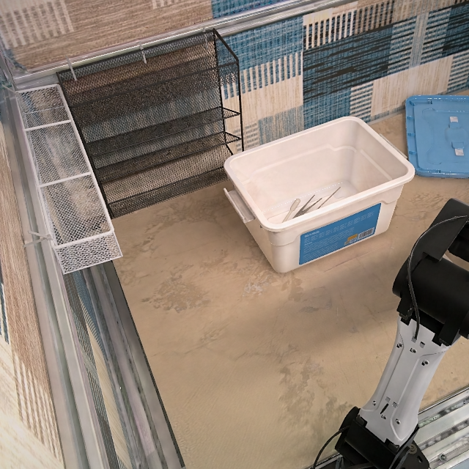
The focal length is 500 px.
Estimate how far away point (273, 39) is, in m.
1.131
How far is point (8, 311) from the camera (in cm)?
43.2
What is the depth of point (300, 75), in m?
1.227
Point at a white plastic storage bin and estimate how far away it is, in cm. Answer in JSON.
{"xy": [341, 144], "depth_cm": 114.2}
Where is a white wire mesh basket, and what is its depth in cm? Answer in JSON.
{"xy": [54, 245], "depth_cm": 62.9}
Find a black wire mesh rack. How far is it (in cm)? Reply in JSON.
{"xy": [236, 63], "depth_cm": 92.9}
